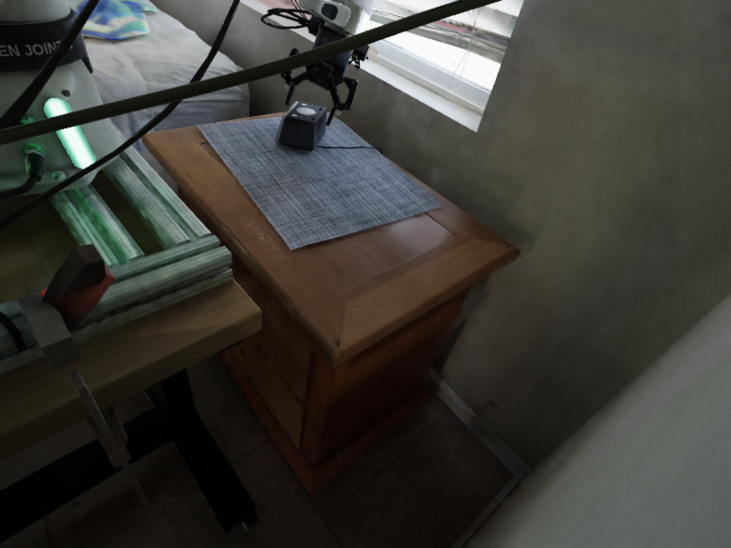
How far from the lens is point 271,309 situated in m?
0.69

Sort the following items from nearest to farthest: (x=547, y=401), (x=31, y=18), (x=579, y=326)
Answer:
(x=31, y=18) → (x=579, y=326) → (x=547, y=401)

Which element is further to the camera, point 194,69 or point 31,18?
point 194,69

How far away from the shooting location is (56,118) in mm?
127

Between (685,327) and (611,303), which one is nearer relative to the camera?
(685,327)

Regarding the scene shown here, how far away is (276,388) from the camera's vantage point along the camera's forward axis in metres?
0.83

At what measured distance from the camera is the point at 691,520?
156 mm

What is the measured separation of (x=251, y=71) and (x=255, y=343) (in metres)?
0.77

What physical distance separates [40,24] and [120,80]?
82.1cm

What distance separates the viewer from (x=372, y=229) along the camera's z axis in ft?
2.30

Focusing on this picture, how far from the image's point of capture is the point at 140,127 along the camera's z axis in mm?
1109

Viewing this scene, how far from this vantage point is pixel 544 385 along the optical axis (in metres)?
0.89

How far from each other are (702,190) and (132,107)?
695 millimetres

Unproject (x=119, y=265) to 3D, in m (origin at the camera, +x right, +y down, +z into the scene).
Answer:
(-0.224, -0.007, 0.366)

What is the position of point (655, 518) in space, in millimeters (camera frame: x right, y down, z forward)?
(133, 112, 185)

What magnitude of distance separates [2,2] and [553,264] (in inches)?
32.31

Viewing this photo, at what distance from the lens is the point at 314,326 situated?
20.67 inches
